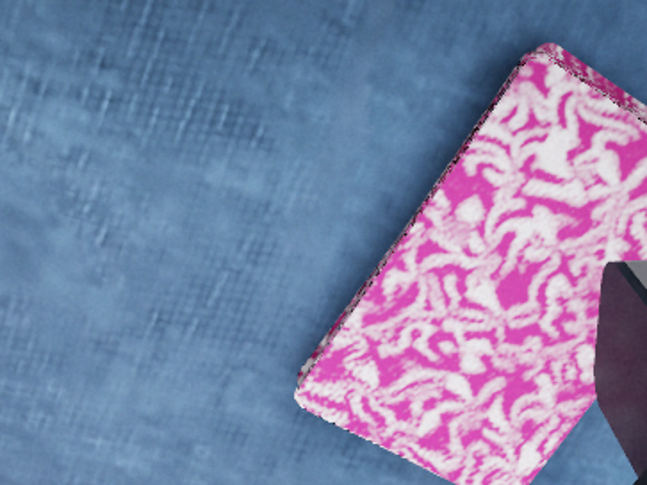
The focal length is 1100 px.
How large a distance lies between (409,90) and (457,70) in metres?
0.010

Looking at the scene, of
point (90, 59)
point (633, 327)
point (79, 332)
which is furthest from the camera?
point (79, 332)

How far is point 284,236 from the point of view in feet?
0.741

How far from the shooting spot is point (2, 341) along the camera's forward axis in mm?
231

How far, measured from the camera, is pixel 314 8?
0.209 meters

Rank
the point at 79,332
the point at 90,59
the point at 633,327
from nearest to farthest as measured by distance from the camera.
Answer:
the point at 633,327, the point at 90,59, the point at 79,332

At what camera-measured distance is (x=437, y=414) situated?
0.771 feet

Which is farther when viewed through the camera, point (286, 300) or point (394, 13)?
point (286, 300)

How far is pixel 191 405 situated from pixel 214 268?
3.3 centimetres

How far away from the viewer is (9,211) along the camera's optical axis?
22.0cm

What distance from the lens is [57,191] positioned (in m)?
0.219

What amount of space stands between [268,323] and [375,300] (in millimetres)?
25

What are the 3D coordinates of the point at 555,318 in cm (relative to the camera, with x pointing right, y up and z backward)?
(4.8, -1.6, -22.8)

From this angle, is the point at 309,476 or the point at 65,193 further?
the point at 309,476

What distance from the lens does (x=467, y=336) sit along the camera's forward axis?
0.748 ft

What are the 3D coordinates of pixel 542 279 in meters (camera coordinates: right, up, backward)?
(0.045, -0.007, -0.224)

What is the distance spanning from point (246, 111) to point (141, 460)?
84 millimetres

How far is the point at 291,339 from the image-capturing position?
0.771 feet

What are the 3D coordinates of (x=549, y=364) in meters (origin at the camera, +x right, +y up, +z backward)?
(0.048, -0.026, -0.233)

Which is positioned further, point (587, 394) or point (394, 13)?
point (587, 394)

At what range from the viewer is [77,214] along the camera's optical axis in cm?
22.1
